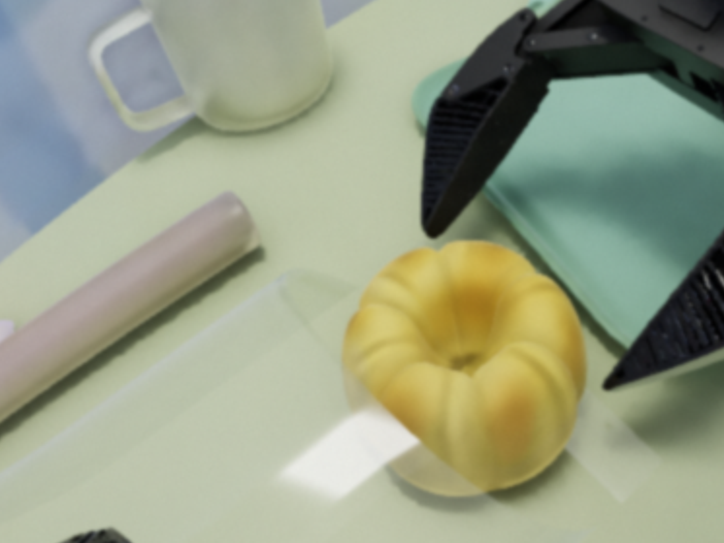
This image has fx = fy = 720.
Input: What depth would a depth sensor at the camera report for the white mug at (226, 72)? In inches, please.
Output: 14.4
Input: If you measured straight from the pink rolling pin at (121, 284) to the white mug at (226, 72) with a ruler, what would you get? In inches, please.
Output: 5.1
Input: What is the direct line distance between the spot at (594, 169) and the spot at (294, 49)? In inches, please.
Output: 6.6
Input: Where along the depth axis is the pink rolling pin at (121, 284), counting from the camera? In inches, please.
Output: 12.1
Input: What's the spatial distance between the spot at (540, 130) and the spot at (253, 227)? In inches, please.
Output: 6.1
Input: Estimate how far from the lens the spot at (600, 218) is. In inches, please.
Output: 12.5
